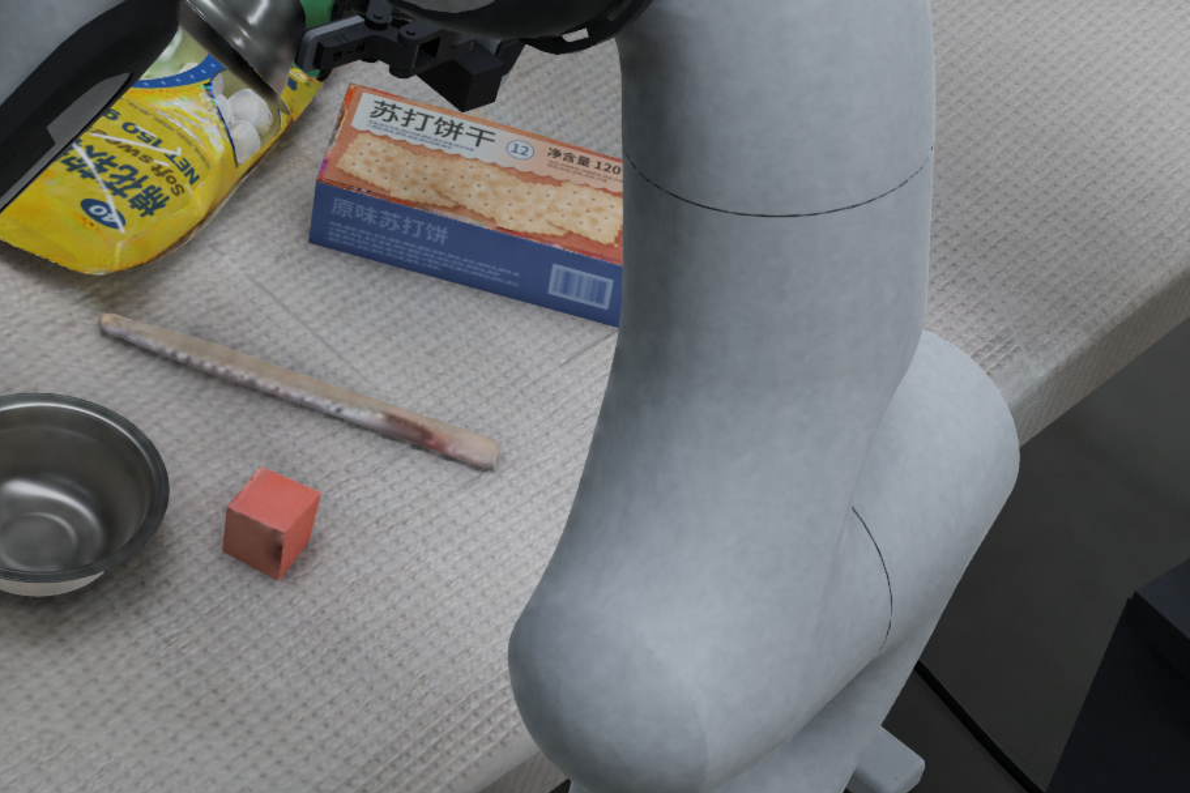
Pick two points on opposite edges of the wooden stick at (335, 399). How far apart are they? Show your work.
True size ~ 23.8 cm
Endpoints: (99, 318), (498, 456)
Apparent size = sqrt((498 - 99)**2 + (456 - 318)**2) = 422 px
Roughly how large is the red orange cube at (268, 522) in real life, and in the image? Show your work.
True size ~ 5.0 cm
Endpoints: (248, 564), (290, 479)
Apparent size = sqrt((290 - 248)**2 + (564 - 479)**2) = 95 px
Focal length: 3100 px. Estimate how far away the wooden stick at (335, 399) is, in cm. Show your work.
Depth = focal length * true size / apparent size = 3100 * 23.8 / 422 = 174.8 cm
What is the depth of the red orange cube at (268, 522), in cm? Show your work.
Depth = focal length * true size / apparent size = 3100 * 5.0 / 95 = 163.2 cm
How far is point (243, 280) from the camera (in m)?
1.787
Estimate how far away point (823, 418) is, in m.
1.098
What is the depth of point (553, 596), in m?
1.133
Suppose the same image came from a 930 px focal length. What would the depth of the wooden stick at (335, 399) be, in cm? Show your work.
Depth = focal length * true size / apparent size = 930 * 23.8 / 422 = 52.5 cm
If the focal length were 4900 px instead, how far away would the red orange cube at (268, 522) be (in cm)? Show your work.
Depth = focal length * true size / apparent size = 4900 * 5.0 / 95 = 257.9 cm
